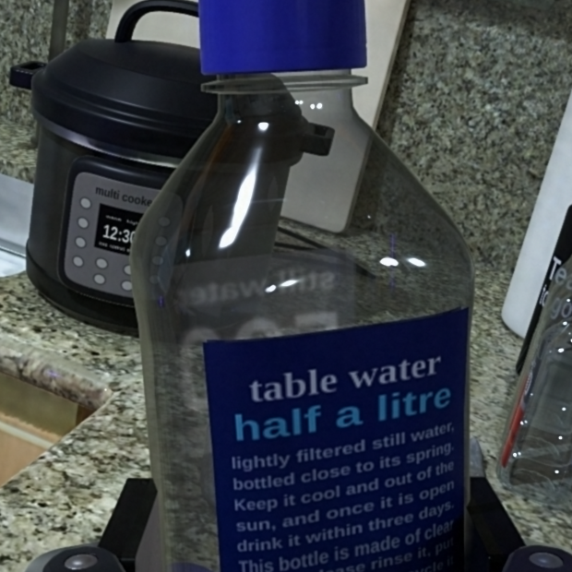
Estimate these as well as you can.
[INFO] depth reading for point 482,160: 47.0 inches
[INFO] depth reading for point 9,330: 31.1 inches
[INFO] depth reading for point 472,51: 45.4 inches
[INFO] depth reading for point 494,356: 37.6 inches
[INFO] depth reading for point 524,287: 39.7 inches
